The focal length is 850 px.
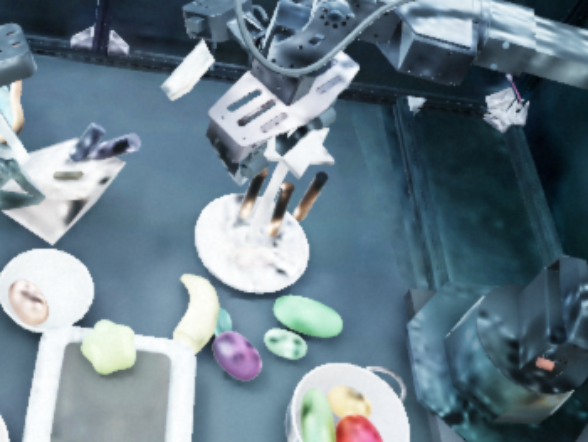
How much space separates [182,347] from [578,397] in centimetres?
43.9

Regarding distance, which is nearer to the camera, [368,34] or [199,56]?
[368,34]

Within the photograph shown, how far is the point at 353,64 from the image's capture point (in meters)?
0.738

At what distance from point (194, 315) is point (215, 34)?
1.103 feet

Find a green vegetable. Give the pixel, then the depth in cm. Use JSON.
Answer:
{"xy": [330, 325], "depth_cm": 95.4}

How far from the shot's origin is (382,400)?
0.913 metres

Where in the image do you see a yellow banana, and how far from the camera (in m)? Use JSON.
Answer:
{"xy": [195, 328], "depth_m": 0.892}

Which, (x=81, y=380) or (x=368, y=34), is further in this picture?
(x=81, y=380)

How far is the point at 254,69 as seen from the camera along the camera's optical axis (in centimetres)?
69.0

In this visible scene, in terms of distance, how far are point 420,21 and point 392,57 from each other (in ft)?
0.122

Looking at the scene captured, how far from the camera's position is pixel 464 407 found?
3.064 ft

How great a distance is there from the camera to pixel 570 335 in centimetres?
82.7

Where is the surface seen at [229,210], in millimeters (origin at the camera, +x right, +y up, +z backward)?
(-79, 12, -1031)

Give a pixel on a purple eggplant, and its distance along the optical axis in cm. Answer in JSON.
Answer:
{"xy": [242, 360], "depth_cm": 88.6}

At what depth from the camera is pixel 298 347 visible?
36.53 inches

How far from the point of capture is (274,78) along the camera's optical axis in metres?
0.679

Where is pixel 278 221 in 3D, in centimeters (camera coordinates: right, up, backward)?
(-1.8, 0.0, -92.1)

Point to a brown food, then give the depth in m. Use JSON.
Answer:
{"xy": [21, 299], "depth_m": 0.855}

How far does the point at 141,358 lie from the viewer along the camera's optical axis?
2.766ft

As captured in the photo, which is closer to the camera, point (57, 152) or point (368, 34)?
point (368, 34)

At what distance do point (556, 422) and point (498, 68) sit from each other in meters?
0.486
